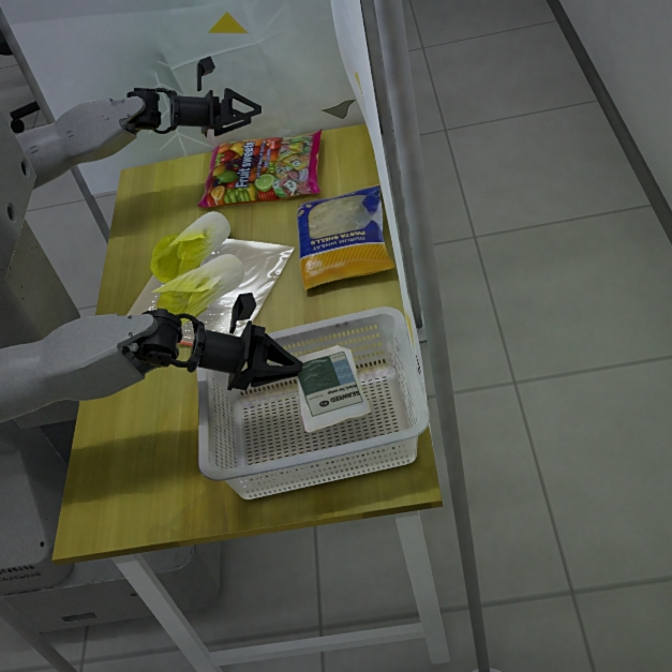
depth reading for the yellow white cabbage near (183,256): 5.4 feet.
range to the white storage basket near (396,373): 4.7 feet.
the colorful candy bag near (295,175) range from camera: 5.9 feet.
foreground pick, point (529,267) vs point (561,403): Point (561,403).
